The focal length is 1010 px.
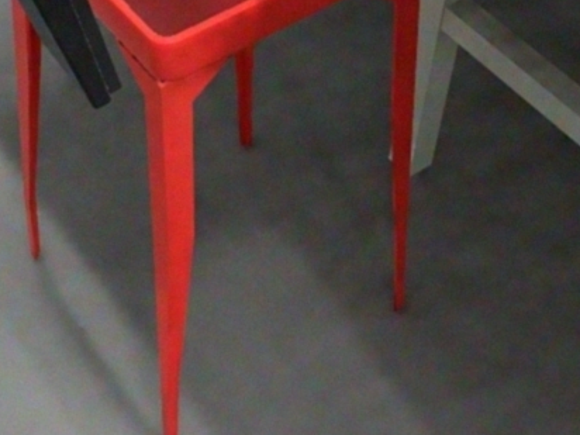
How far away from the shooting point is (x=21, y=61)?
1.060 meters

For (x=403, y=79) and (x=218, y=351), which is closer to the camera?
(x=403, y=79)

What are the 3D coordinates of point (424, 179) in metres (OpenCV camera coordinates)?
(0.193, -0.055, 1.467)

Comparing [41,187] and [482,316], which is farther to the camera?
[41,187]

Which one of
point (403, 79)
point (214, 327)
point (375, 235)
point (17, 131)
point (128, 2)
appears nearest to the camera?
point (128, 2)

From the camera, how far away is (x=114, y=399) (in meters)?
1.237

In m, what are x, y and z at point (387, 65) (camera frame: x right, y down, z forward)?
(0.154, -0.239, 1.607)

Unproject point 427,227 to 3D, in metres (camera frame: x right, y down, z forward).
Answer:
(0.190, 0.014, 1.414)

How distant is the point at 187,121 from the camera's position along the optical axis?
848mm

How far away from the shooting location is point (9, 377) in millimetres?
1249

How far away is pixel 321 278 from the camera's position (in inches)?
53.41

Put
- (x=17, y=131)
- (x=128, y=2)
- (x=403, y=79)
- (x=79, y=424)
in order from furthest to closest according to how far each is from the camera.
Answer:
(x=17, y=131), (x=79, y=424), (x=403, y=79), (x=128, y=2)

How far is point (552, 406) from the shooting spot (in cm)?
125.3

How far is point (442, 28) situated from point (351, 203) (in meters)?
0.301

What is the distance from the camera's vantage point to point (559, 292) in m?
1.356

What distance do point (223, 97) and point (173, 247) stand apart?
25.49 inches

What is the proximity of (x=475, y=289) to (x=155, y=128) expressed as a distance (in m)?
0.644

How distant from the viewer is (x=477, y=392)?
1261 millimetres

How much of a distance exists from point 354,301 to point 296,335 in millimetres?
93

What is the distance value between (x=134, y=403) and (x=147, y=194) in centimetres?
32.7

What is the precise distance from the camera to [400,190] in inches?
44.76

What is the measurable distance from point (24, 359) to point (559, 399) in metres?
0.668

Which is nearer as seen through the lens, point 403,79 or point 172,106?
point 172,106
